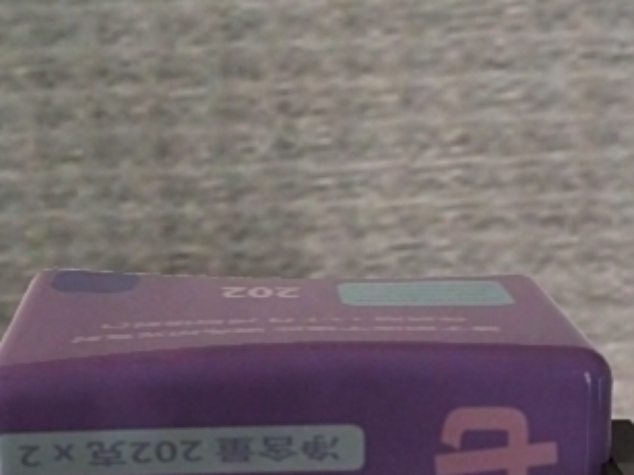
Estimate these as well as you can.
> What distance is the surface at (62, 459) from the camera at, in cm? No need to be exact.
about 13 cm
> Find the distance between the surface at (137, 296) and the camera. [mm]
about 157 mm
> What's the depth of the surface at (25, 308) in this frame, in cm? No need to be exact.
about 15 cm
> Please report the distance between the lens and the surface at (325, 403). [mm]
about 133 mm
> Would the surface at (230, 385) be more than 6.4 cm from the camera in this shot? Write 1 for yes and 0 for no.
1
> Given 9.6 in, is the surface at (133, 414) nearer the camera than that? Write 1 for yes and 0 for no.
1
